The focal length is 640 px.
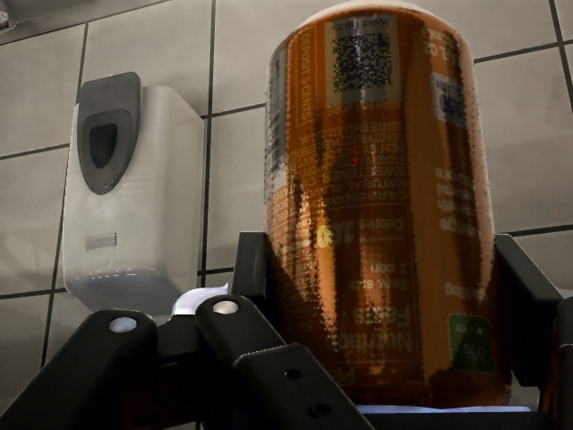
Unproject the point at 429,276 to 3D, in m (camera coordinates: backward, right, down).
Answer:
(-0.130, 0.029, 0.012)

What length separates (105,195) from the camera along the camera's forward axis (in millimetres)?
677

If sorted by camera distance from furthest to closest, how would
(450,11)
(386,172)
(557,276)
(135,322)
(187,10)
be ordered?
(187,10)
(450,11)
(557,276)
(386,172)
(135,322)

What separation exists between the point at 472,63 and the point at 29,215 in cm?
77.2

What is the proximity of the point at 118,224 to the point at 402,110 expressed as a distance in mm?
558

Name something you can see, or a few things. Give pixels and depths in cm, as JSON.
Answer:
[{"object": "wall-mounted dispenser", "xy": [116, 96], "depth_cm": 70.3}]

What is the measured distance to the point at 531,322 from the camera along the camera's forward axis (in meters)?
0.134

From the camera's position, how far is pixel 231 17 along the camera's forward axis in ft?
2.754

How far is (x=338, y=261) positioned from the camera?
13.3cm

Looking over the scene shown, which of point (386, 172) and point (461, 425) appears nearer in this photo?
point (461, 425)

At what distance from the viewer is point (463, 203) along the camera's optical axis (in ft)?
0.461

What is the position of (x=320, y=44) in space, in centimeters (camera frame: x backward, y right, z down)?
(-15.4, 0.8, -4.1)

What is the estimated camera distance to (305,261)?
13.8 cm

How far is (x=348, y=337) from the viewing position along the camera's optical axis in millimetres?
127

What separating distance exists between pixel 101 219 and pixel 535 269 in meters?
0.581

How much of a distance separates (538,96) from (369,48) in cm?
56.7

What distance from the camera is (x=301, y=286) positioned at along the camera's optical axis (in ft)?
0.449

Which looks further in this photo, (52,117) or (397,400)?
(52,117)
